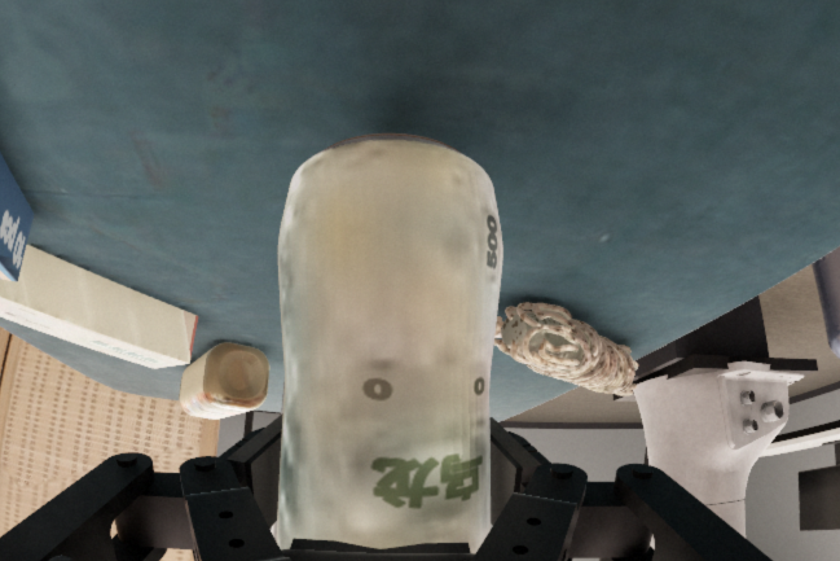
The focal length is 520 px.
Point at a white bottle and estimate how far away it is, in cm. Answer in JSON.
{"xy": [360, 451], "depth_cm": 10.7}
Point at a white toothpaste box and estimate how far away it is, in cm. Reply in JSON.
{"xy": [82, 292], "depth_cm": 30.6}
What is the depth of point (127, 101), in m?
0.163
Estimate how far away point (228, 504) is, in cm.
8.1
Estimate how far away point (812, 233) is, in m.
0.217
